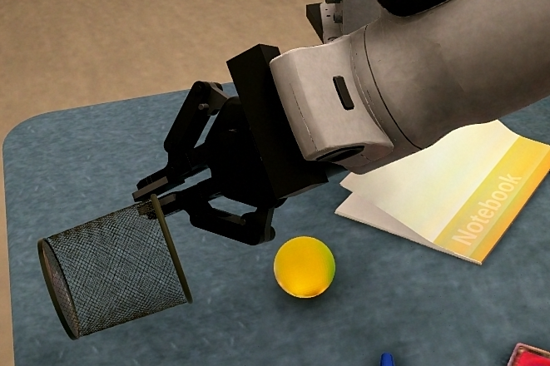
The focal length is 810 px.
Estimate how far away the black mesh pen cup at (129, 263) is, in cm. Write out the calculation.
Actual span: about 9.4 cm
Endpoints: (49, 292), (175, 248)
Span in the image = sqrt((175 - 49)^2 + (292 - 248)^2) = 133 px
Distance from the camera = focal length * actual span / span in the image = 810 * 9.4 / 133 = 57.2 cm
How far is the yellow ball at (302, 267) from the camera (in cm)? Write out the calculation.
Actual span: about 5.1 cm
Endpoints: (273, 267), (335, 267)
Span in the image = 335 - 273 = 62 px
Distance from the camera = focal length * actual span / span in the image = 810 * 5.1 / 62 = 66.6 cm
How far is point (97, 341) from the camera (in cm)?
66.8
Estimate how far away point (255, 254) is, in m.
0.744
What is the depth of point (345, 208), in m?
0.784
